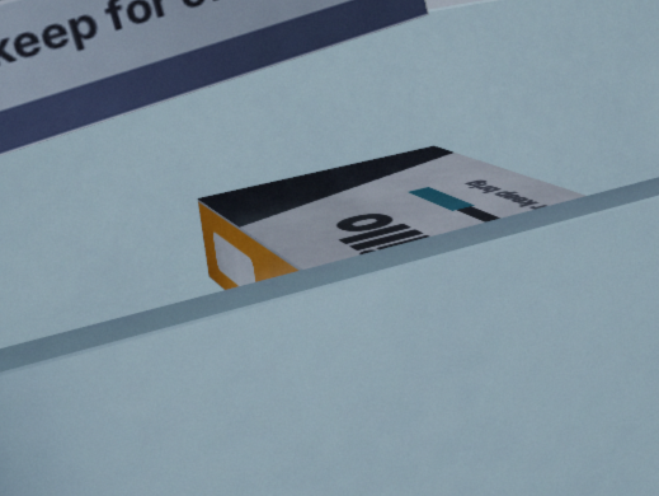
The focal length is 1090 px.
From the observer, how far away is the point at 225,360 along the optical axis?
0.12m

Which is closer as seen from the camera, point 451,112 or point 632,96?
point 451,112

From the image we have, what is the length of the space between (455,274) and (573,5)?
245 mm

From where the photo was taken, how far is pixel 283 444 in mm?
128

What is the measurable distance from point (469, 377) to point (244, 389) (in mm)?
31

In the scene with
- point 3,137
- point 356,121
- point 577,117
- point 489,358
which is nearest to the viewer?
point 3,137

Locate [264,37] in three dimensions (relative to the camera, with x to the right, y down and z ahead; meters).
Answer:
(-0.007, -0.024, 0.124)

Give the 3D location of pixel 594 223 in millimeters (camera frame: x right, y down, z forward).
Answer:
(32, -3, 134)

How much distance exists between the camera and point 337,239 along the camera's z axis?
24.6 cm

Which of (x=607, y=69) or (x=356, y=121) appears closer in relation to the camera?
(x=356, y=121)

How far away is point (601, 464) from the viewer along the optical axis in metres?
0.16

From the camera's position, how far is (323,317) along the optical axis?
0.399ft

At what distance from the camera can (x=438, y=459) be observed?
0.14 meters

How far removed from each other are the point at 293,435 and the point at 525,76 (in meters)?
0.24

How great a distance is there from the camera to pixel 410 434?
137 millimetres

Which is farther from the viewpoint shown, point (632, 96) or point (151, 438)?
point (632, 96)

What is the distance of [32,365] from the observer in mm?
106

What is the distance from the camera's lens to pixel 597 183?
0.34m

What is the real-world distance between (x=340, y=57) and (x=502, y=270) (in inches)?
7.80

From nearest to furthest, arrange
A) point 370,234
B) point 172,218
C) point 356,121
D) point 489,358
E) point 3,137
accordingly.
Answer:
point 3,137, point 489,358, point 370,234, point 172,218, point 356,121

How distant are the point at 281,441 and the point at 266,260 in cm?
12.5

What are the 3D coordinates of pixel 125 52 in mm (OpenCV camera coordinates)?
(-22, -21, 118)

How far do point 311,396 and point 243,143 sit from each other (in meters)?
0.19
